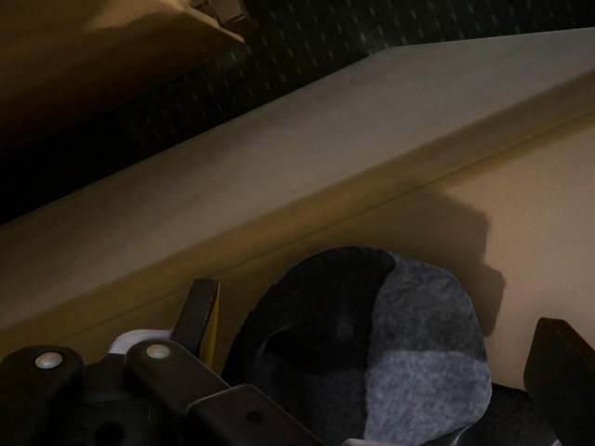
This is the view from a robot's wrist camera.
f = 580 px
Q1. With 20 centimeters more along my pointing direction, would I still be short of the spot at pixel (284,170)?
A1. No.

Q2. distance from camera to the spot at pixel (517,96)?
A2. 18.0 centimeters.

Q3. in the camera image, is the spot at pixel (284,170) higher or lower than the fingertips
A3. The spot at pixel (284,170) is higher in the camera image.

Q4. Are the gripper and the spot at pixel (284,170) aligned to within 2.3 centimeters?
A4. No.

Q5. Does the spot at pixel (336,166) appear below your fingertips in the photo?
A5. No.

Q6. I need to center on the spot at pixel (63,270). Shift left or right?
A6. Confirmed: left.

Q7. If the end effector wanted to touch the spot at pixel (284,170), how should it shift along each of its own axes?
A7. The gripper should go 2.6 centimeters left, 2.4 centimeters up and 7.7 centimeters forward.

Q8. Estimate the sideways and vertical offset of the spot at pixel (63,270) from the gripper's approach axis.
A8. To center the spot at pixel (63,270) on the tool axis, the gripper moves 11.9 centimeters left and 1.8 centimeters down.

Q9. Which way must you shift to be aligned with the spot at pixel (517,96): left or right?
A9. Easy: right.

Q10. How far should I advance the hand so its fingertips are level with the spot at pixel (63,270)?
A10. 7.0 centimeters forward.

